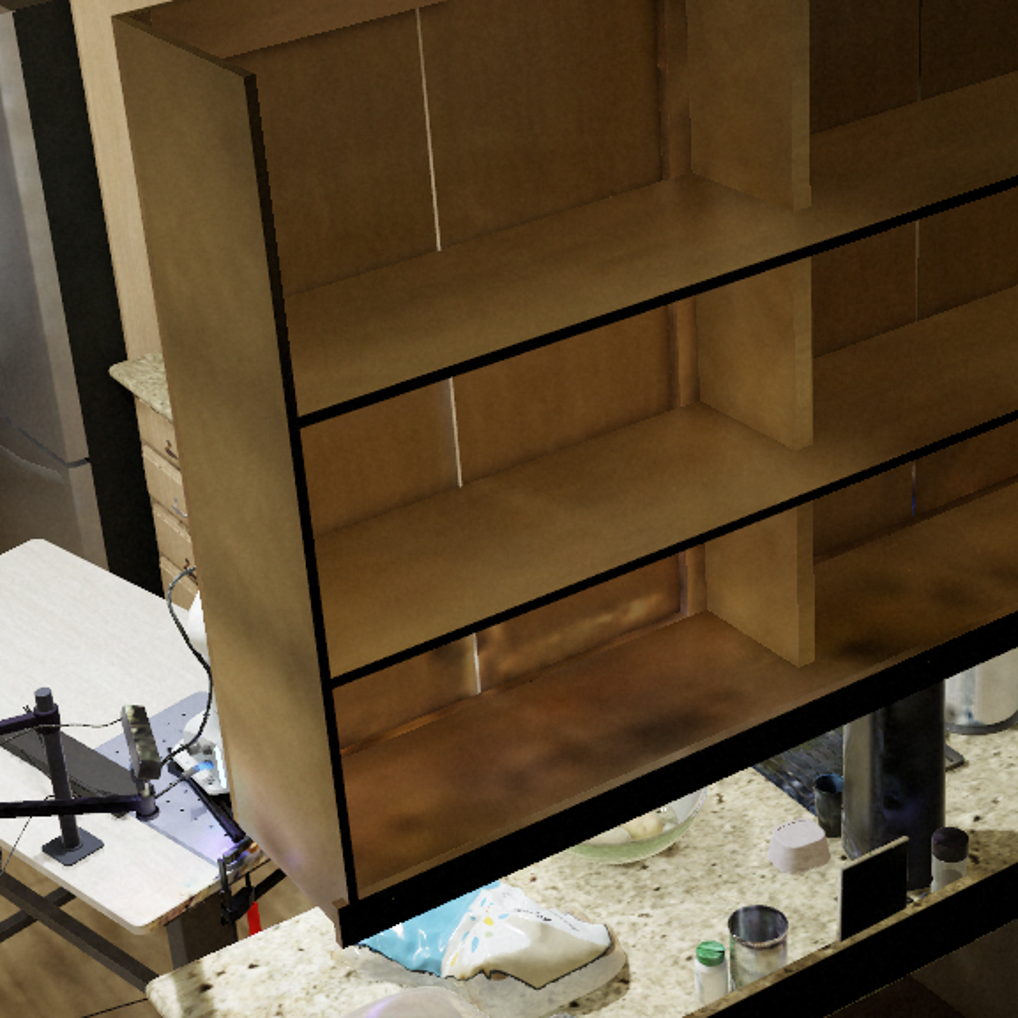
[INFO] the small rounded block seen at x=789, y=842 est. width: 0.10 m
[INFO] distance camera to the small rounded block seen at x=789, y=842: 3.47 m
